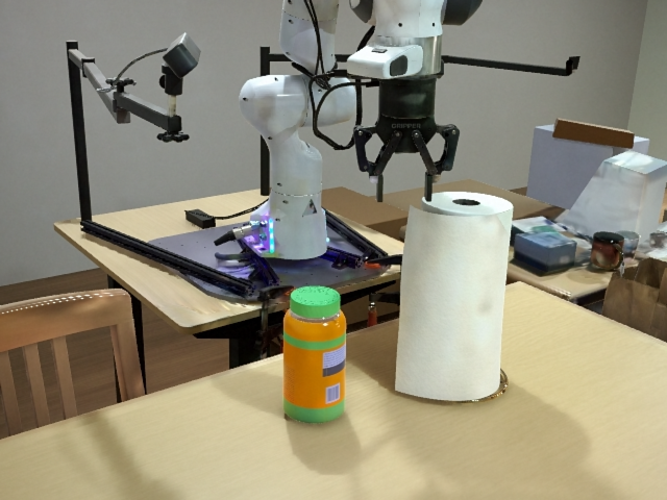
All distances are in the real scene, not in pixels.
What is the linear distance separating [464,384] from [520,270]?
1480mm

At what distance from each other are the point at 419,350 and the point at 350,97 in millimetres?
677

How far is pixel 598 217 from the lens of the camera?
2.884 metres

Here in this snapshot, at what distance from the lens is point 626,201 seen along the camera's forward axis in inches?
109.21

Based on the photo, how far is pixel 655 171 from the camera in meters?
2.763

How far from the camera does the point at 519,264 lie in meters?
2.632

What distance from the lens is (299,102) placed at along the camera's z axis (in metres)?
1.603

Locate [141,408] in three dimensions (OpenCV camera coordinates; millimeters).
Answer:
(-281, 232, 1141)

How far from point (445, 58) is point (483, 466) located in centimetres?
152.9

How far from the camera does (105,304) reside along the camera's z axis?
1273 millimetres

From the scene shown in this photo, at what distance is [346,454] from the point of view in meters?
1.050

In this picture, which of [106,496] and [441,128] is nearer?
[106,496]

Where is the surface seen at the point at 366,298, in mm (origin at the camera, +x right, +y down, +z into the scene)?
(126, 185, 2989)

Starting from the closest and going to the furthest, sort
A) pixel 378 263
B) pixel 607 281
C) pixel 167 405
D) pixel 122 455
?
pixel 122 455
pixel 167 405
pixel 378 263
pixel 607 281

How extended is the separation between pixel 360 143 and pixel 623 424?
0.564 meters

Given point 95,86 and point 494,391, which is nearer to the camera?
point 494,391

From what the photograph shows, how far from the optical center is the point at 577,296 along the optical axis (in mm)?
2398
